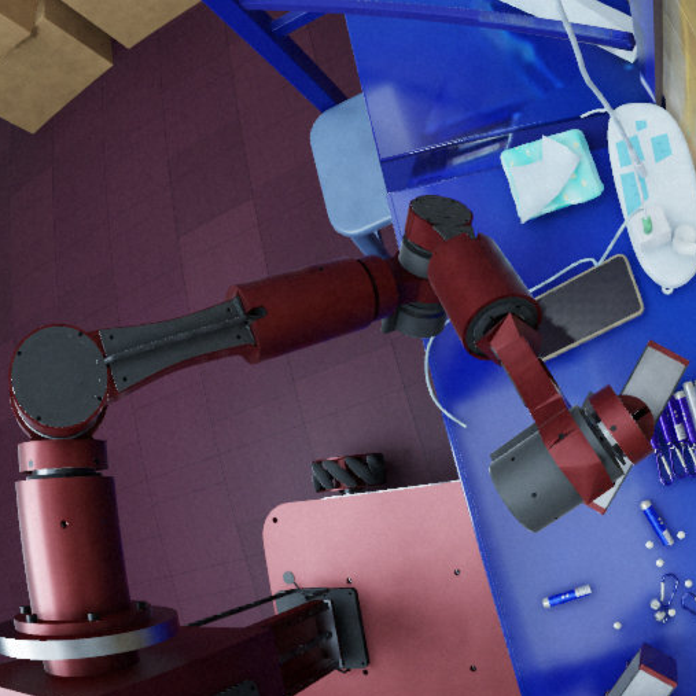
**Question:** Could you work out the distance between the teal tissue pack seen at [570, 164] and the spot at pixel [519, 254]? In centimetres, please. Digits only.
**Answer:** 13.6

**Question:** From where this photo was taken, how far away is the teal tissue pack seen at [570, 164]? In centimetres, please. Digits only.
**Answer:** 74.1

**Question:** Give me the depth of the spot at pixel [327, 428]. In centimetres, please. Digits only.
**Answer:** 171.7

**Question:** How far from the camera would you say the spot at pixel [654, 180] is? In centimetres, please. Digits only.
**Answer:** 72.5

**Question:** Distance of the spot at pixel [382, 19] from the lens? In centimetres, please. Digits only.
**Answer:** 97.6

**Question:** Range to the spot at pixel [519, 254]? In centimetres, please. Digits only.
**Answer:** 81.8

